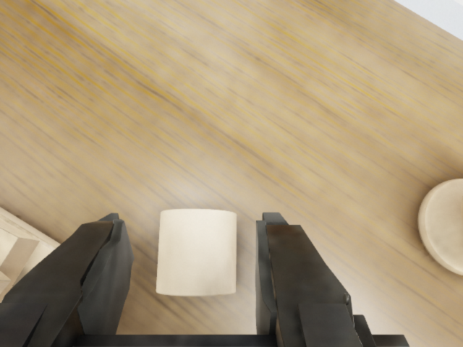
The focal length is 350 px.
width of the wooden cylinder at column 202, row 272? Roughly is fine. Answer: Roughly 0.03 metres.
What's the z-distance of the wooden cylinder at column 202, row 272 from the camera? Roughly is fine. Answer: Somewhere near 0.12 metres.
